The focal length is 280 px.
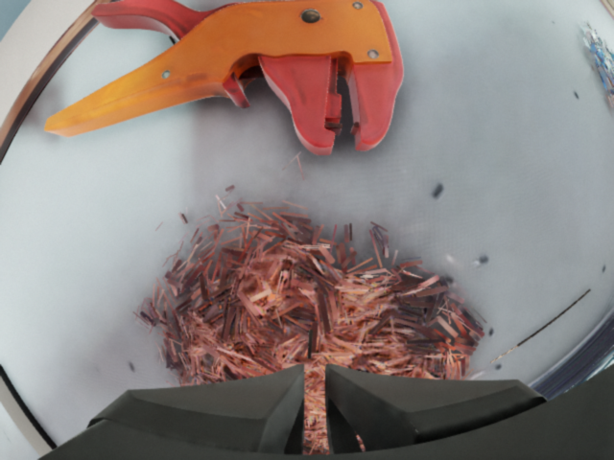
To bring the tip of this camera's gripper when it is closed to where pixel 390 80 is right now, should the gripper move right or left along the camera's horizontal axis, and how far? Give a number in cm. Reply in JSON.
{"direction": "right", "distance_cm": 2.8}

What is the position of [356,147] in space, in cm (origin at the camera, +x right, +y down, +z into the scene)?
(1.9, -3.2, 10.1)

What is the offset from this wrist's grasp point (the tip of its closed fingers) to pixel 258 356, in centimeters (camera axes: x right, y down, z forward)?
(-2.3, -0.2, 1.6)

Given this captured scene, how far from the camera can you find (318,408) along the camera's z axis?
0.333 feet

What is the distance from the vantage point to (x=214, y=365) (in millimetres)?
112

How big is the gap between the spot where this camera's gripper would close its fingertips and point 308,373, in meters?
0.008

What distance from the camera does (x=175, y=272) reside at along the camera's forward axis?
0.11 metres

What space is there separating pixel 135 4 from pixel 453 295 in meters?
0.21

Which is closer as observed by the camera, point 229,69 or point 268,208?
point 229,69

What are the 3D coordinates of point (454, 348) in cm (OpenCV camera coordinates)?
(6.7, 5.4, 10.5)

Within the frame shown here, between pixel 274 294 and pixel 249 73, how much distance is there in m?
0.09

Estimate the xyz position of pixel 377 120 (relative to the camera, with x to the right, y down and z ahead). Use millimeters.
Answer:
(24, -38, 89)

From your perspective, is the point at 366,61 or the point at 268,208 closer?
the point at 366,61

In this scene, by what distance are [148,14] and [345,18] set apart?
9.3 centimetres

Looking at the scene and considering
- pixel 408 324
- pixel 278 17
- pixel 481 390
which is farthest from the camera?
pixel 408 324

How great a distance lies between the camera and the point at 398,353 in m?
0.11

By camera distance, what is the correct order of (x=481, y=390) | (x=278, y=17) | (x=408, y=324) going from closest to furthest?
(x=481, y=390)
(x=278, y=17)
(x=408, y=324)

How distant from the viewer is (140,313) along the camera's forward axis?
11.2 cm

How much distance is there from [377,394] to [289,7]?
124mm

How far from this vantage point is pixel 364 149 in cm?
9.9

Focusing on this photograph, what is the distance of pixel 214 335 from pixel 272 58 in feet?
0.38

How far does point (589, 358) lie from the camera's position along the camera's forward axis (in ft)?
0.35

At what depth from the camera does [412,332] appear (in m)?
0.11

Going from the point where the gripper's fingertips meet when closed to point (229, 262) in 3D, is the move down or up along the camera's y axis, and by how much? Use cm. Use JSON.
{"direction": "up", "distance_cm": 4.2}

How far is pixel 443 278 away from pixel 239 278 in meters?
0.09

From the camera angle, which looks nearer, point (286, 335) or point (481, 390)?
point (481, 390)

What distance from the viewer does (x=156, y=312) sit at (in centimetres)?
11.3
